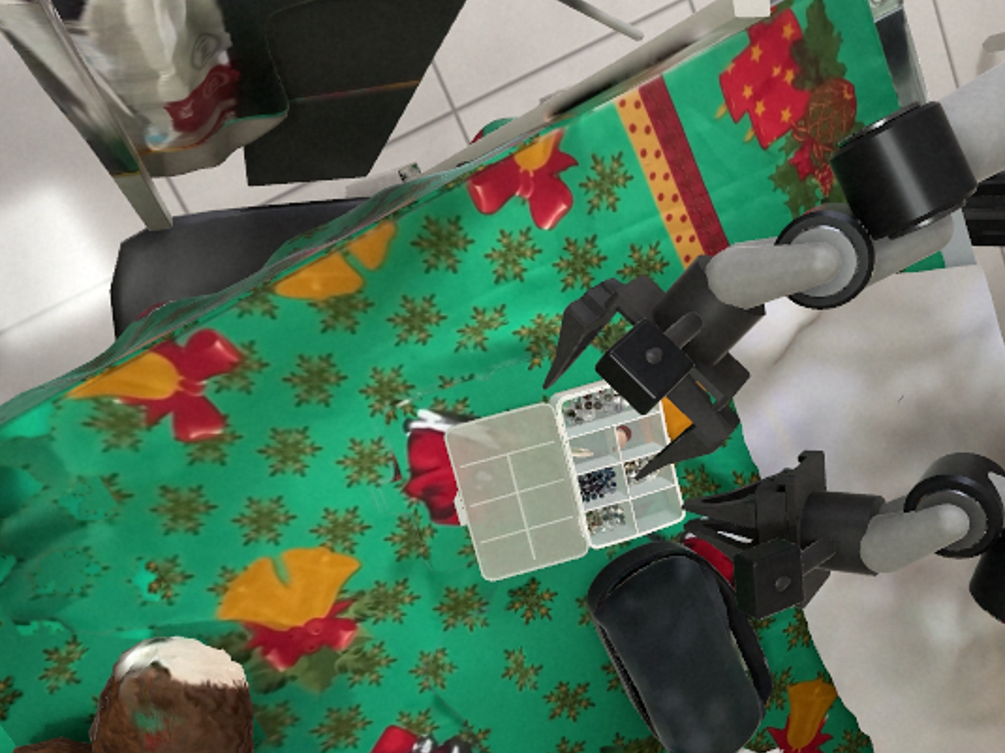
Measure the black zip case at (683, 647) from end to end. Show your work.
Real span ≈ 21.4 cm
Endpoints: (633, 548), (736, 752)
Apparent span = √((736 − 633)² + (752 − 548)²) = 229 px
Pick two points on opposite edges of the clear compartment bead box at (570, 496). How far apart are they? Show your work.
Real span ≈ 13.6 cm
Endpoints: (543, 402), (586, 552)
Apparent span = √((586 − 543)² + (552 − 402)²) = 156 px
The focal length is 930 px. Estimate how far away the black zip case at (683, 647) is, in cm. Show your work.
Depth = focal length × real span / apparent span = 930 × 21.4 / 229 = 86.9 cm
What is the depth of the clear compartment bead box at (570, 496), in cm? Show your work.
Depth = focal length × real span / apparent span = 930 × 13.6 / 156 = 81.1 cm
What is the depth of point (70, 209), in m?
1.388
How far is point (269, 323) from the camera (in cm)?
70.7
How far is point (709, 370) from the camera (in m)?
0.600
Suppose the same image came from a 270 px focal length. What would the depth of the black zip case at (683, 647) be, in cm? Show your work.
Depth = focal length × real span / apparent span = 270 × 21.4 / 229 = 25.2 cm
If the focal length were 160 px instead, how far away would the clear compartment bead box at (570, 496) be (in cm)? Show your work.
Depth = focal length × real span / apparent span = 160 × 13.6 / 156 = 13.9 cm
